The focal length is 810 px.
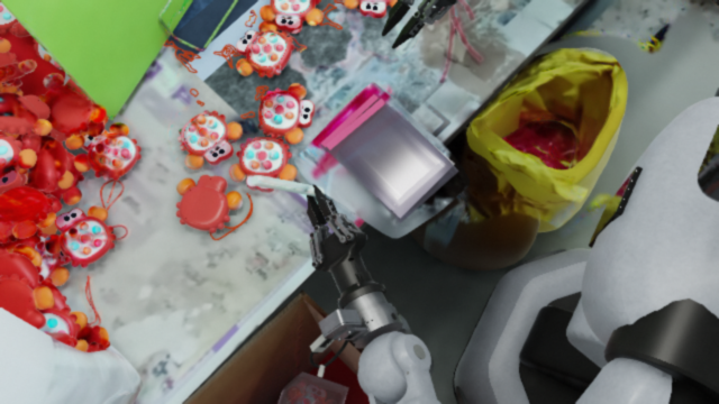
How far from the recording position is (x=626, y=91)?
180.4cm

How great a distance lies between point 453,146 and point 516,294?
0.353 m

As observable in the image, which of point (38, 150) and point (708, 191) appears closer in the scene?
point (708, 191)

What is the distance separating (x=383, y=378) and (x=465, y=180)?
1.428 feet

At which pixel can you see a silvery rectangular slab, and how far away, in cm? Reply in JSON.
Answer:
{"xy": [376, 149], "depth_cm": 134.5}

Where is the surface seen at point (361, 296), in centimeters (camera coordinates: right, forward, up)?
(0.2, 112.9, -13.3)

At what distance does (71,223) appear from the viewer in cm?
134.5

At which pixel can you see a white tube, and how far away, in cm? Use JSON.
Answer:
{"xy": [266, 181], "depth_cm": 114.5}

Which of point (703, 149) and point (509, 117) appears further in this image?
point (509, 117)

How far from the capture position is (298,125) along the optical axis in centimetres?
140.0

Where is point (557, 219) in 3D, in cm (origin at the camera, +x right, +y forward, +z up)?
(46.3, 188.9, -4.1)

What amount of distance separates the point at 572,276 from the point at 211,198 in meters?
0.826

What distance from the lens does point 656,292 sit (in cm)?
78.0

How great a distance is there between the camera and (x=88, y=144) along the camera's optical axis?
4.556 ft

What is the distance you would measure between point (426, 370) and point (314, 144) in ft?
1.597

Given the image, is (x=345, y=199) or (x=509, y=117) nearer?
(x=345, y=199)

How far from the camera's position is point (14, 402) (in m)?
0.948

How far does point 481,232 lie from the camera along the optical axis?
1.829 metres

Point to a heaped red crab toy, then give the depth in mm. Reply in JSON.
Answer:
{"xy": [11, 109], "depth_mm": 1289}

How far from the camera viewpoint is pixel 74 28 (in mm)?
1223
